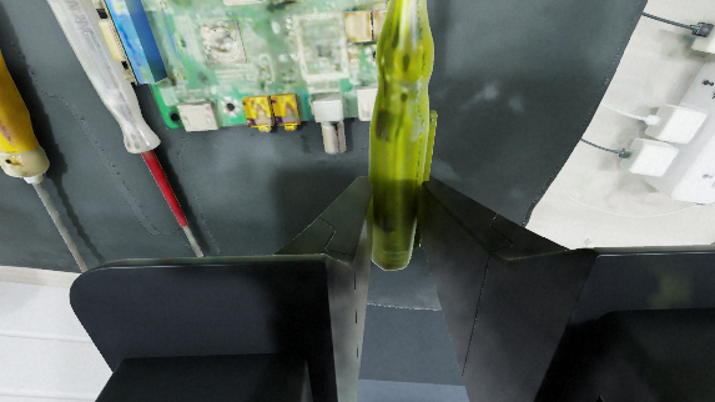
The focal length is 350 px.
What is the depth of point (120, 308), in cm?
3.9
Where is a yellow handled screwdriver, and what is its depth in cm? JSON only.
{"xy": [0, 122], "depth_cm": 14.0}
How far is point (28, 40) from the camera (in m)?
0.140
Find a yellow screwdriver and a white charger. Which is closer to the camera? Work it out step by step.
Yellow screwdriver: pixel (411, 145), depth ≈ 8.9 cm
White charger: pixel (668, 129), depth ≈ 43.9 cm
Depths: 8.9 < 43.9
Closer to the camera: yellow screwdriver
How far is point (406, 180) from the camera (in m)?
0.095
